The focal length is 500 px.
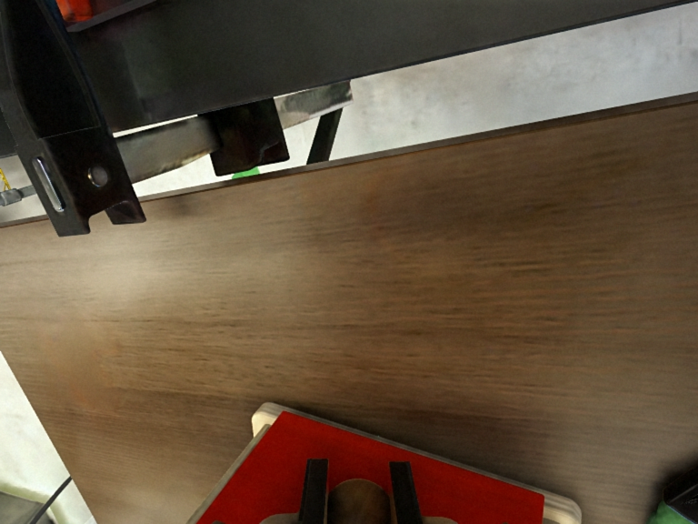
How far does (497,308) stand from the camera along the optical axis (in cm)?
17.7

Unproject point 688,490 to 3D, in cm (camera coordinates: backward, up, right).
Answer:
(-16.8, -7.6, 11.3)

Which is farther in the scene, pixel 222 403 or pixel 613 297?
pixel 222 403

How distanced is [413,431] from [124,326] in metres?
0.163

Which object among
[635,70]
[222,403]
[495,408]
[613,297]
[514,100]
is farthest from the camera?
[514,100]

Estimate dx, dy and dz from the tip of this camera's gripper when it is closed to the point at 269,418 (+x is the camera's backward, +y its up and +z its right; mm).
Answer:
(-61, 4, -41)

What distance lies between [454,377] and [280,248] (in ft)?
0.283

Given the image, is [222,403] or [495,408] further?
[222,403]

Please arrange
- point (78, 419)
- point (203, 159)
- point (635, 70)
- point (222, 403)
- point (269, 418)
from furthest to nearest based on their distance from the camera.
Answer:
point (203, 159), point (635, 70), point (78, 419), point (222, 403), point (269, 418)

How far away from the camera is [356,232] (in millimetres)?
188

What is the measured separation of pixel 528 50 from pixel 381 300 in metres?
0.716

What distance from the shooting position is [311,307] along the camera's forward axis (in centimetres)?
21.2

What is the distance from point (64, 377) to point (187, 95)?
227 millimetres

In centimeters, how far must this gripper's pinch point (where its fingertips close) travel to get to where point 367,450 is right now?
3.6

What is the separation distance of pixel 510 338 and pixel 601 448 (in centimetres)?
5.3

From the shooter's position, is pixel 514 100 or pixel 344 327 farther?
pixel 514 100

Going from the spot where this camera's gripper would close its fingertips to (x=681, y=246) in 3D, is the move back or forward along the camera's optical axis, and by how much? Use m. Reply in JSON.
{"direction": "back", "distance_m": 0.031}

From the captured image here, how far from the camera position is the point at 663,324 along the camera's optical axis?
157 millimetres

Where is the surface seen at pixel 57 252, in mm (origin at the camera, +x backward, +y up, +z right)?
(-269, 5, -155)

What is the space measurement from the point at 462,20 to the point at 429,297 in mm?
93

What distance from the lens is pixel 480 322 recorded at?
0.599 feet

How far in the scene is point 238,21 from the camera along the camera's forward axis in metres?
0.163

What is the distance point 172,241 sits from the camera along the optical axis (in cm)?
23.0

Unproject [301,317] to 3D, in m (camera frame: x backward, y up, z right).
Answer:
(-0.217, -0.024, -0.021)

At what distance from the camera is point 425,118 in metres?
0.876

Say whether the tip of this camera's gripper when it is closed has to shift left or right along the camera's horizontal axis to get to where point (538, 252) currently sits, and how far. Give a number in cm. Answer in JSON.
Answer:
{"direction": "right", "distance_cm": 5.8}

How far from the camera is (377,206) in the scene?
180 mm
